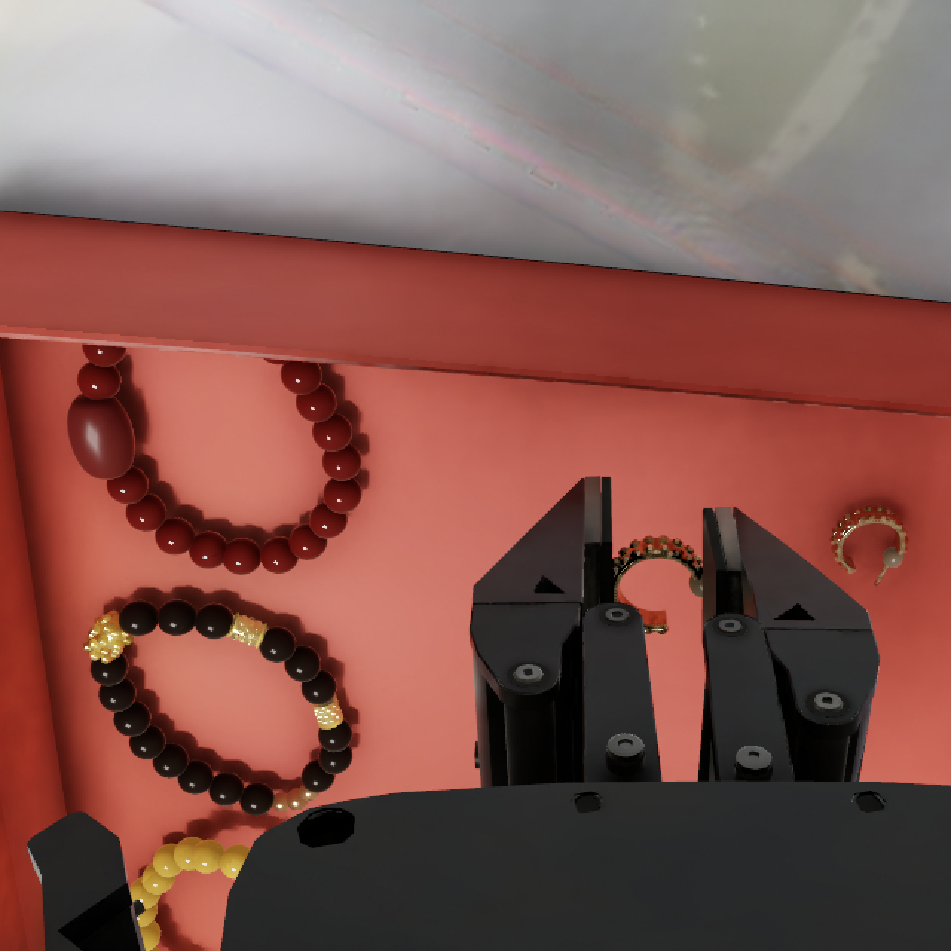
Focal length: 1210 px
1. left or right of the gripper, the black bead bracelet at column 229, row 789? Answer in JSON.
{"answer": "left"}
2. Compared with the jaws, is the red bead bracelet at column 104, row 416 on the left or the right? Answer in JSON.
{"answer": "left"}
3. Would a 9 cm advance of the TCP along its approach vector fall short of the red bead bracelet at column 104, row 416? Answer in JSON.
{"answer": false}
4. If I want the jaws centered on the red bead bracelet at column 104, row 416 vertically in the wrist view, how far up or down do I go in centimetres? Answer in JSON. Count up as positive.
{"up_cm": 0.8}
5. Quick one: depth of the black bead bracelet at column 229, row 789 in centimetres? Answer in JSON.
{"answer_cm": 29.7}
6. In the picture from the camera on the wrist, what's the up/down difference between the black bead bracelet at column 229, row 789 and the gripper's direction line in centimetres? Answer in JSON. Positive means up.
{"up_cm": -9.8}
